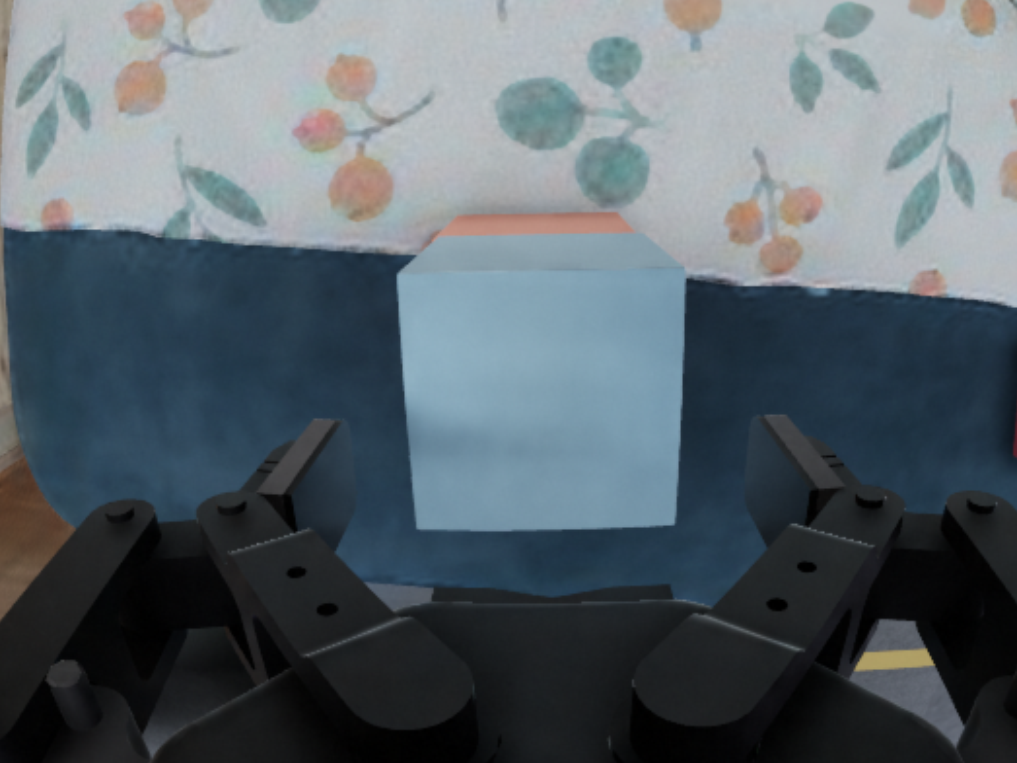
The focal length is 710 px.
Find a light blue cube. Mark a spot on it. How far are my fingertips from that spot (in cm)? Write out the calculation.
Where the fingertips would meet: at (549, 451), depth ≈ 15.3 cm
Light blue cube: at (549, 417), depth ≈ 17.5 cm
Forward = object depth - fingertip depth = 17.5 - 15.3 = 2.2 cm
Right of the fingertips ≈ 0.0 cm
Down from the fingertips ≈ -0.3 cm
Distance = √(forward² + right² + down²) = √(2.2² + 0.0² + (-0.3)²) = 2.2 cm
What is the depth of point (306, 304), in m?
0.313
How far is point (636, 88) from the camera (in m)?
0.296
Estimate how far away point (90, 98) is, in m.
0.290
